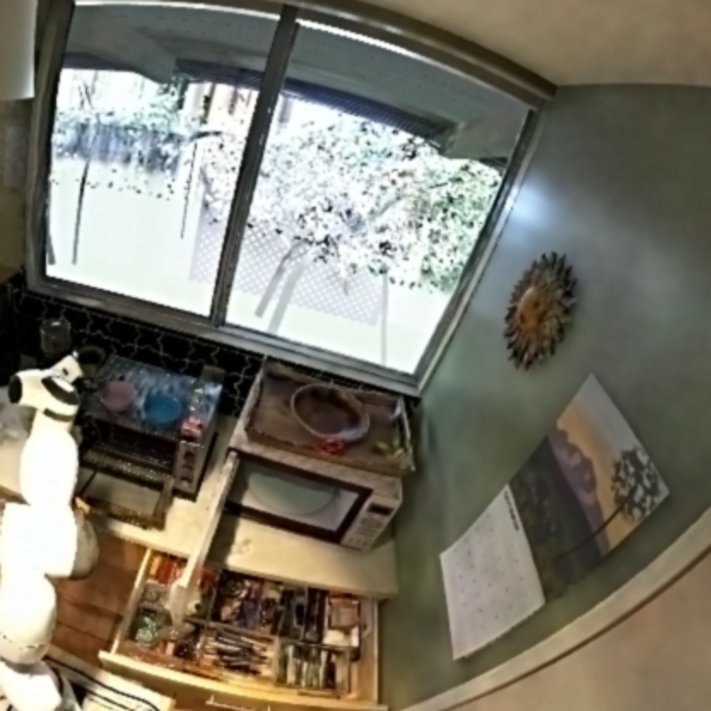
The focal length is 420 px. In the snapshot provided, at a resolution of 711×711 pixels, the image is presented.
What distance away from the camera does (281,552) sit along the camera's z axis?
3.892 ft

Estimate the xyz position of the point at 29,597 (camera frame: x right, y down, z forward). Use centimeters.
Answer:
(-45.7, 35.2, 39.9)

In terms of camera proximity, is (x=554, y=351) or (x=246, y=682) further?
(x=246, y=682)

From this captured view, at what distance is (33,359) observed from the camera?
4.630ft

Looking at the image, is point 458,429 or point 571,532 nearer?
point 571,532

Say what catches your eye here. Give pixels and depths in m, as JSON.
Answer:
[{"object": "open wooden drawer", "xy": [347, 706], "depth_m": 0.869}, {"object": "brown dish", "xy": [330, 423], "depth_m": 1.295}, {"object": "white microwave", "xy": [370, 491], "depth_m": 1.152}]

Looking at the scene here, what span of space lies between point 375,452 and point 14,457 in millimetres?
1208

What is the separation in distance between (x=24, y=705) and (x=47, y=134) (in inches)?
64.03

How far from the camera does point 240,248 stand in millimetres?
1363

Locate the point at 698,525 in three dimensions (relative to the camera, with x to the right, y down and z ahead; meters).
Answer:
(0.465, 0.211, 0.397)

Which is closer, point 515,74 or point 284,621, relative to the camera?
point 515,74

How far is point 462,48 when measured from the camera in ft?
3.147

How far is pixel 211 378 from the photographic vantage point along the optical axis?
57.60 inches

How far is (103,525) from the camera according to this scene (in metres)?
1.008

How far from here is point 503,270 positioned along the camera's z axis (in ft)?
3.941

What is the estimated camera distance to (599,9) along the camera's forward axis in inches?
17.87

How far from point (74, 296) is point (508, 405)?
1532mm

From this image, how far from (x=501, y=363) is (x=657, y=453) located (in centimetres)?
58.2
